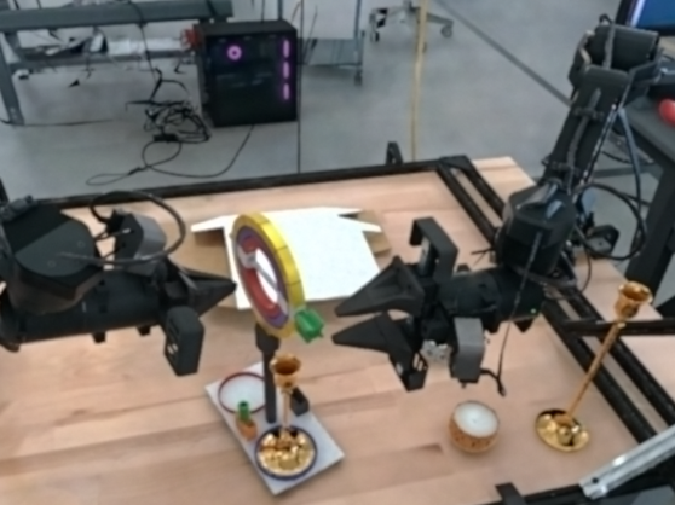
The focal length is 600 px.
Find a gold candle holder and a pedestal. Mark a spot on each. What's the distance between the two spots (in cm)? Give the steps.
Gold candle holder: at (295, 453), depth ~ 70.3 cm
Pedestal: at (230, 393), depth ~ 78.0 cm
Gap in the image plane ~ 10.7 cm
Depth gap = 78.0 - 70.3 = 7.7 cm
Distance = sqrt(gap in the image plane**2 + depth gap**2) = sqrt(10.7**2 + 7.7**2) = 13.2 cm
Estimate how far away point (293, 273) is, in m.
0.532
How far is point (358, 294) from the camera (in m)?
0.540
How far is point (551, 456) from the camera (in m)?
0.746
